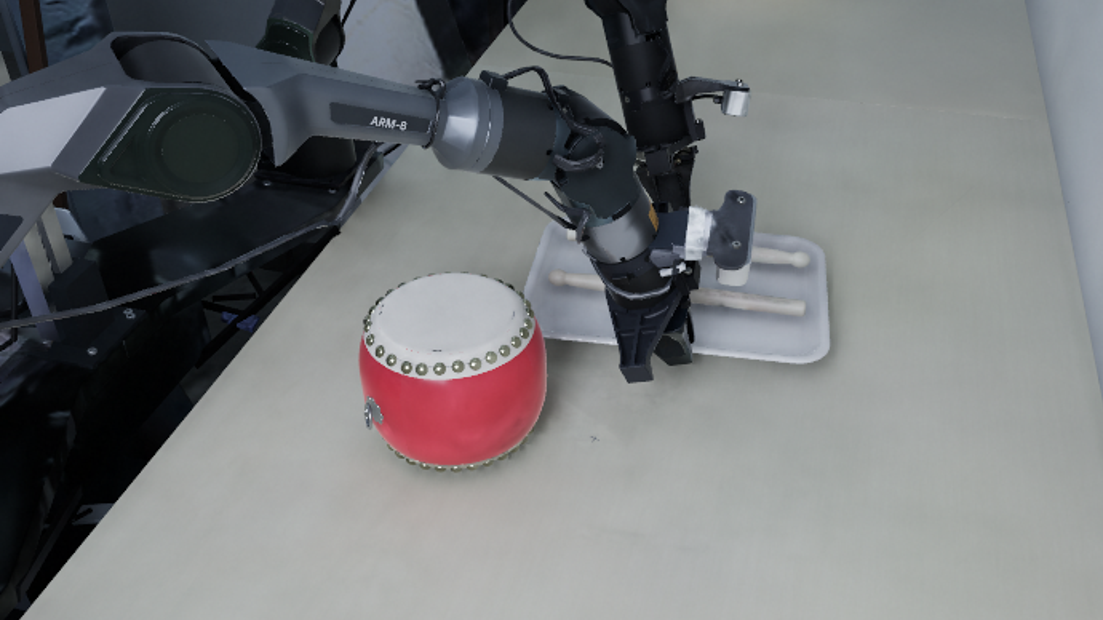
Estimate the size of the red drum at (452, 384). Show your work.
Physical size ≈ 14.7 cm
Edge pixels: (452, 273), (452, 471)
Size in the image = 471 - 273 = 198 px
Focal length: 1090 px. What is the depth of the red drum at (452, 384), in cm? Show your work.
Distance from the camera = focal length · physical size / size in the image = 1090 · 14.7 / 198 = 80.9 cm
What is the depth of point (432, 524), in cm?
76.3
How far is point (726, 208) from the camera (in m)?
0.79
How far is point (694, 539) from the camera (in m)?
0.75
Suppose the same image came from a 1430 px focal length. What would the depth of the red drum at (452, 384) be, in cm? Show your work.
Distance from the camera = focal length · physical size / size in the image = 1430 · 14.7 / 198 = 106.2 cm
